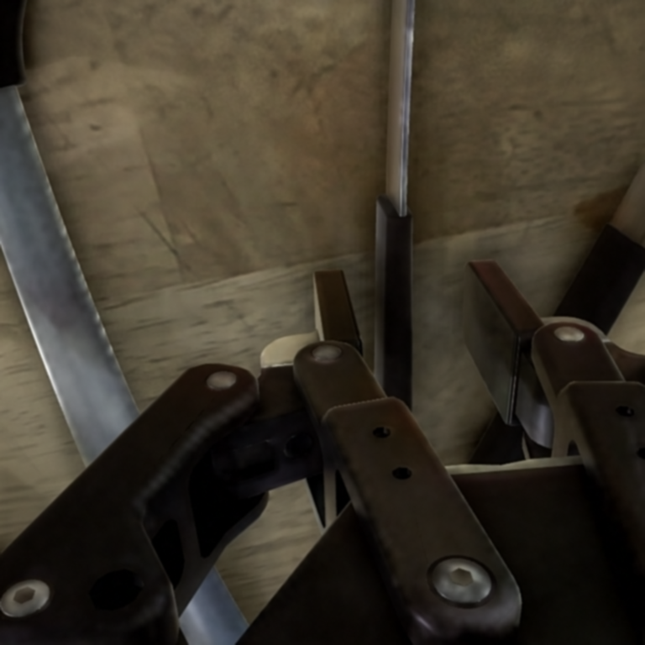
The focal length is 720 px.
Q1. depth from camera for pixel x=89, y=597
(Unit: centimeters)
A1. About 7.8 centimeters from the camera.

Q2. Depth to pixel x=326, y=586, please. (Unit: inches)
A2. Its depth is about 3.2 inches.

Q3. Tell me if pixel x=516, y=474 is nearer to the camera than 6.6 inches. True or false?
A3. True

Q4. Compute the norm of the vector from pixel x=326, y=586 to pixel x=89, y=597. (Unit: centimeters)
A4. They're about 2.6 centimeters apart.

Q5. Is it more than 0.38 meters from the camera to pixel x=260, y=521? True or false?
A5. False

